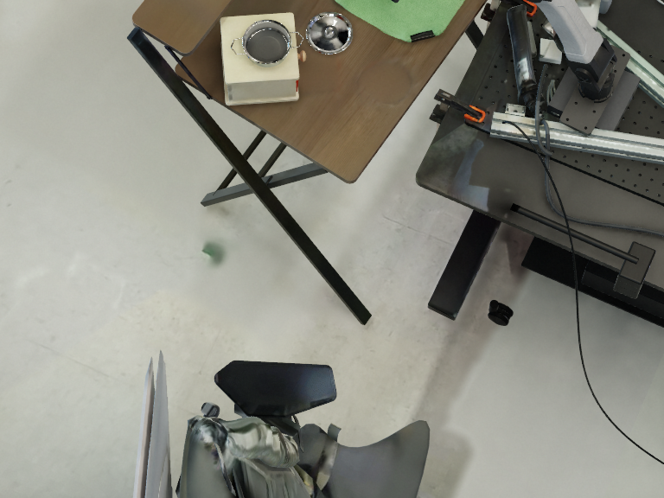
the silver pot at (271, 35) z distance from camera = 4.51 m
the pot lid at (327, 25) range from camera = 4.64 m
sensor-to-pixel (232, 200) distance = 5.27 m
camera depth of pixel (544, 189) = 4.48 m
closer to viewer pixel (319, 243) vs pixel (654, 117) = pixel (654, 117)
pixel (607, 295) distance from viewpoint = 5.07 m
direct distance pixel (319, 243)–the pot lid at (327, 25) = 0.75 m
